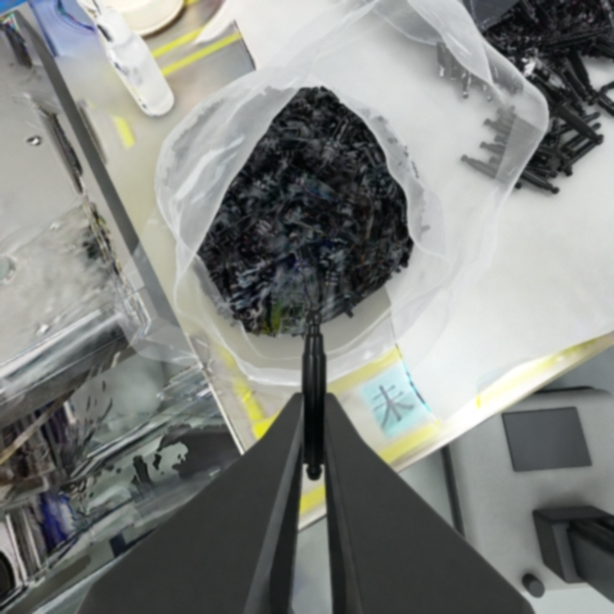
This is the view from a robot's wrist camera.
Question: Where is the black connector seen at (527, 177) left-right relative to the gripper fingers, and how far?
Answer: right by 18.0 centimetres

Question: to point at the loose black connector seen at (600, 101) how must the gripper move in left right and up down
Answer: right by 25.6 centimetres / up by 11.8 centimetres

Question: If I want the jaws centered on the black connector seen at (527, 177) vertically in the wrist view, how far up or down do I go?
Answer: up by 5.6 centimetres

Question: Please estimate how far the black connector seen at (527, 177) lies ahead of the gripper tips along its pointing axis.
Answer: 22.8 centimetres

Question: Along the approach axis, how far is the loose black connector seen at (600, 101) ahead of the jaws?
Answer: 27.7 centimetres

